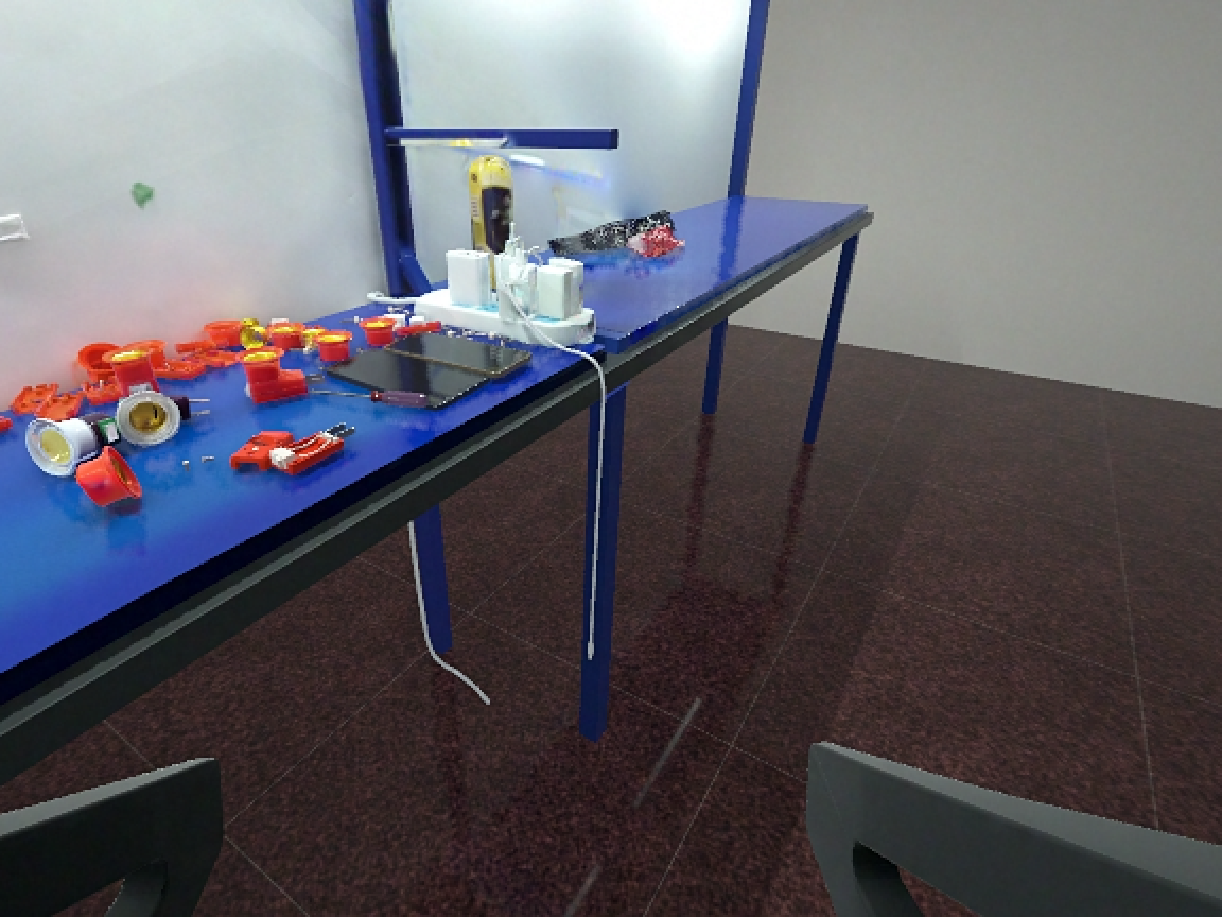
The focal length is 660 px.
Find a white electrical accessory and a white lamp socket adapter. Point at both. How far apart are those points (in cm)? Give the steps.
White electrical accessory: at (552, 310), depth ≈ 79.2 cm
White lamp socket adapter: at (134, 417), depth ≈ 56.6 cm
Gap across the image ≈ 38.9 cm
Depth gap = 79.2 - 56.6 = 22.6 cm
Total distance = √(gap across the image² + depth gap²) = √(38.9² + 22.6²) = 45.0 cm
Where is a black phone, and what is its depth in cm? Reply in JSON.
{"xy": [363, 370], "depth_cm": 69.5}
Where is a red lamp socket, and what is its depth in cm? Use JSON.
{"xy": [272, 381], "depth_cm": 63.3}
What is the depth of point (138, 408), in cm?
56.7
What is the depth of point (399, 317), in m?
0.842
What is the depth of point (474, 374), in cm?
68.3
